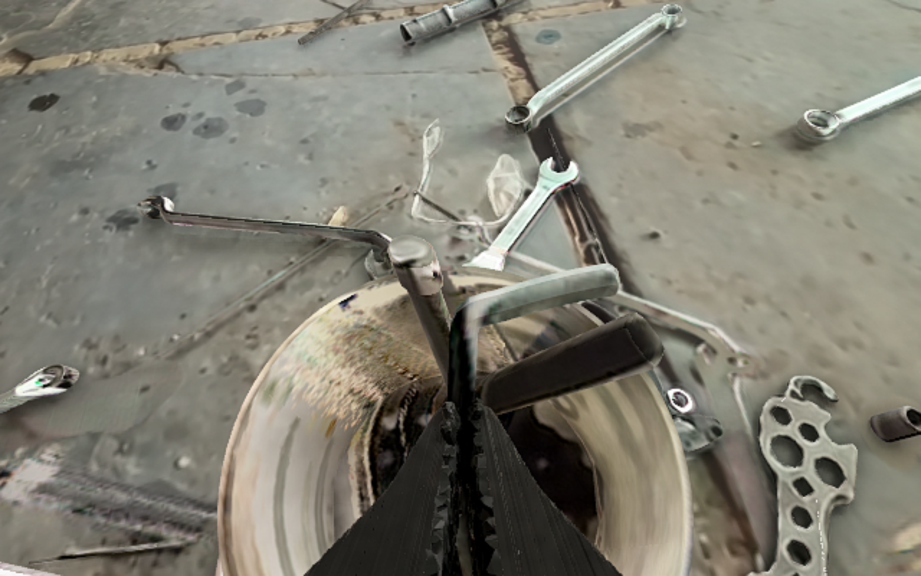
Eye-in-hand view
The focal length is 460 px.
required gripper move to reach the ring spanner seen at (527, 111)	right 5.2 cm, then up 2.2 cm, then forward 34.8 cm
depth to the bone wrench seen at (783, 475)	24.9 cm
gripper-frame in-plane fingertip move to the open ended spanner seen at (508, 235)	right 3.1 cm, then down 5.1 cm
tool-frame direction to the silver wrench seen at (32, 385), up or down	down
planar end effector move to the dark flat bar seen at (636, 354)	right 4.6 cm, then up 0.1 cm
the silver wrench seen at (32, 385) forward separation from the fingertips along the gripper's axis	14.4 cm
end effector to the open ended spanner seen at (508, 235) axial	24.2 cm
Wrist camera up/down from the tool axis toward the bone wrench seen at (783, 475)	down
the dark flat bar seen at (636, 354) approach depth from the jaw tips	2.5 cm
